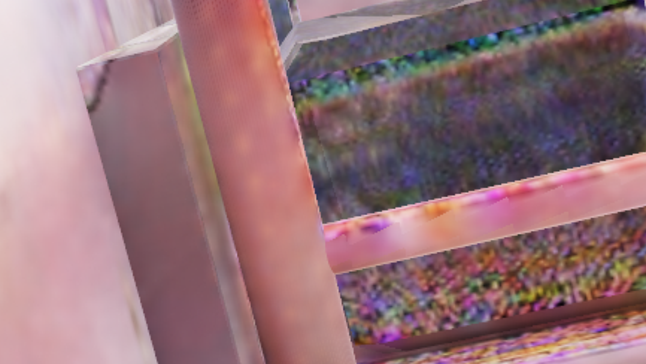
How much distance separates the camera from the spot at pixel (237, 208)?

0.678 m

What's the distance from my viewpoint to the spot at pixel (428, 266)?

0.815 m

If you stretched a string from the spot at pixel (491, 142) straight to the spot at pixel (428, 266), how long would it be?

0.110 m

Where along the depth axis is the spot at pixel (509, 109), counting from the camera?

0.791 m

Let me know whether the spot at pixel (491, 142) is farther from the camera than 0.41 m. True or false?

true

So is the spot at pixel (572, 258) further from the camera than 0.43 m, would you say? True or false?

true

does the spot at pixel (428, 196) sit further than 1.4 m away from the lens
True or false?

false

